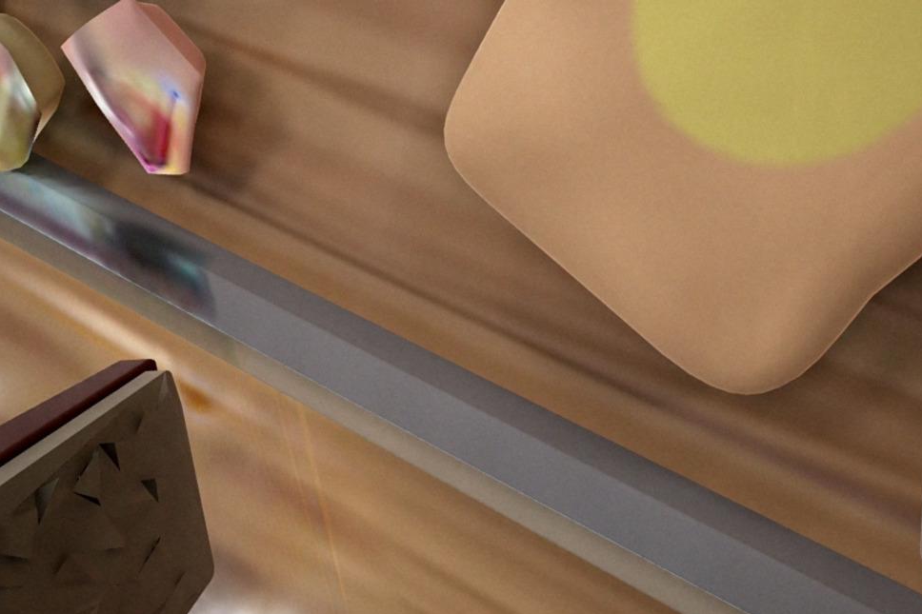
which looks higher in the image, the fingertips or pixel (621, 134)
pixel (621, 134)

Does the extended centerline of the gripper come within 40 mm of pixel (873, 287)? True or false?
false

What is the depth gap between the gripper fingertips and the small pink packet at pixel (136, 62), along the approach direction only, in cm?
about 24 cm

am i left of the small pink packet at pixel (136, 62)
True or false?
false

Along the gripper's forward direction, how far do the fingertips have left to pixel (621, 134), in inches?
about 6 in

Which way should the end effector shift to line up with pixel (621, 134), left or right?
right

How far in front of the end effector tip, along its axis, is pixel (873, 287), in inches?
about 6 in

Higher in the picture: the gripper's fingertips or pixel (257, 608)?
the gripper's fingertips

